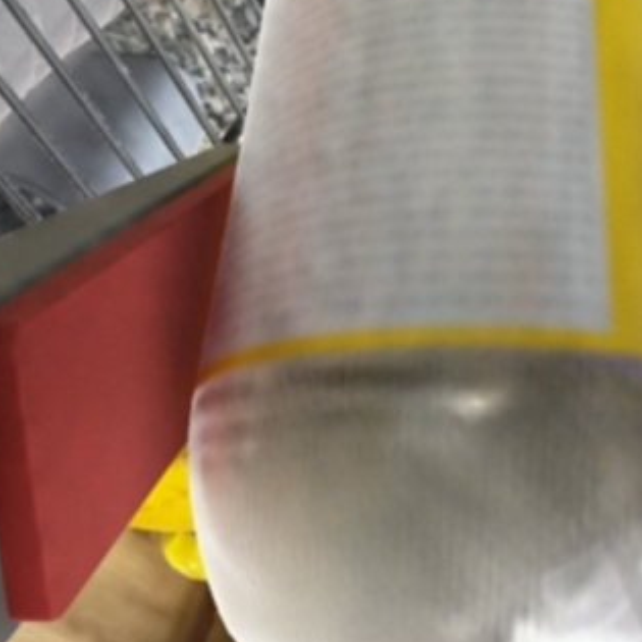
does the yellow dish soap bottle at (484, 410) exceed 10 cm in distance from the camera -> no
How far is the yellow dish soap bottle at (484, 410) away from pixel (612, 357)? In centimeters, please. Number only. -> 1.0
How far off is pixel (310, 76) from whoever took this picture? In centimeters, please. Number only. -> 7.3
